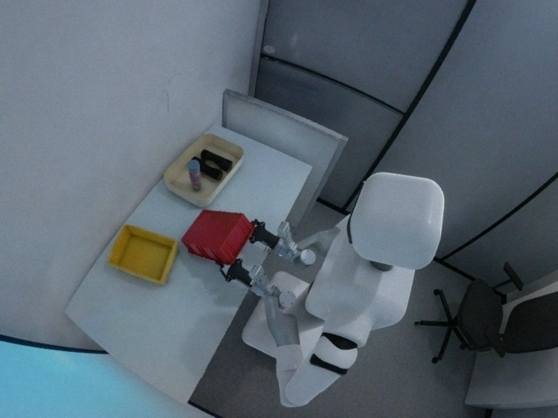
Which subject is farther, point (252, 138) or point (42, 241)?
point (252, 138)

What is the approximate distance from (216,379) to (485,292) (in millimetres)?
1955

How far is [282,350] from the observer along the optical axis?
68.5 centimetres

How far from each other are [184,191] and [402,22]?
4.196 feet

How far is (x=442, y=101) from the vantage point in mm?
1050

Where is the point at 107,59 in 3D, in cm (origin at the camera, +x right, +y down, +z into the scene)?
(-47.6, -41.6, 50.8)

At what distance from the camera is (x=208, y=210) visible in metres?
0.96

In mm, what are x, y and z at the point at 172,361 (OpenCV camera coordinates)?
(-371, 530, 720)

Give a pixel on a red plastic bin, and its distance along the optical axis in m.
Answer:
(224, 227), 0.843 m

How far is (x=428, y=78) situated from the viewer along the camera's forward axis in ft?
3.24

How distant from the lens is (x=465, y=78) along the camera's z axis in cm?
89.1

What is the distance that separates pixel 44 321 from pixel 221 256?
0.77 meters

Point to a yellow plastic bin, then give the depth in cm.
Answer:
(142, 245), 91.4 cm

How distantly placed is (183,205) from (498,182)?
181.3 cm

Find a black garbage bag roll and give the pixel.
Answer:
[206, 154]

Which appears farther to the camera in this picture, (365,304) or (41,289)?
(41,289)

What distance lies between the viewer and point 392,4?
0.80 meters

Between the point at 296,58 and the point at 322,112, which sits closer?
the point at 296,58

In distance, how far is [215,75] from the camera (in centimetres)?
108.6

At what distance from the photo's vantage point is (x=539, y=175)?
96.2 centimetres
